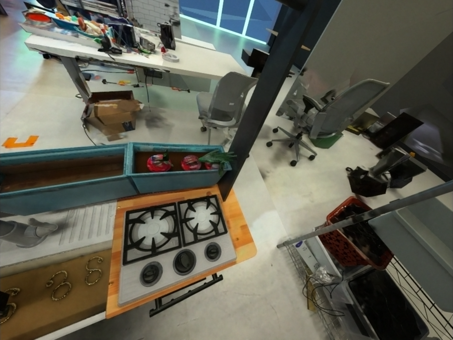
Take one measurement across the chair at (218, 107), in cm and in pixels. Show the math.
True size ≈ 44.8 cm
Opposite edges: (208, 132), (234, 71)
Apparent size = sqrt((234 - 208)^2 + (132 - 71)^2) = 66 px
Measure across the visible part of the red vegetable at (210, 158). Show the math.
True size ≈ 14.5 cm
Opposite edges: (181, 165), (234, 154)
Apparent size = sqrt((234 - 181)^2 + (165 - 154)^2) = 54 px
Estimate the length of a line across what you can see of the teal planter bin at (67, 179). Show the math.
True size ≈ 14.7 cm
Opposite edges: (64, 147), (69, 207)
Apparent size = sqrt((69 - 64)^2 + (207 - 147)^2) = 60 px
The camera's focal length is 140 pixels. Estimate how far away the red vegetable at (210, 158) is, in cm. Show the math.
Distance = focal length * true size / apparent size = 140 * 14.5 / 54 = 37.6 cm
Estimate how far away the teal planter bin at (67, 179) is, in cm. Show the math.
Distance = focal length * true size / apparent size = 140 * 14.7 / 60 = 34.3 cm
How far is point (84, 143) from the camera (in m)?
1.17
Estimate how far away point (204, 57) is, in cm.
141.6
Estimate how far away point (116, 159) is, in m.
0.36
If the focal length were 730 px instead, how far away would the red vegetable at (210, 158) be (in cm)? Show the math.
Distance = focal length * true size / apparent size = 730 * 14.5 / 54 = 196.0 cm
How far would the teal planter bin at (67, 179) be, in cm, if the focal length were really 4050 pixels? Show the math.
Distance = focal length * true size / apparent size = 4050 * 14.7 / 60 = 992.2 cm
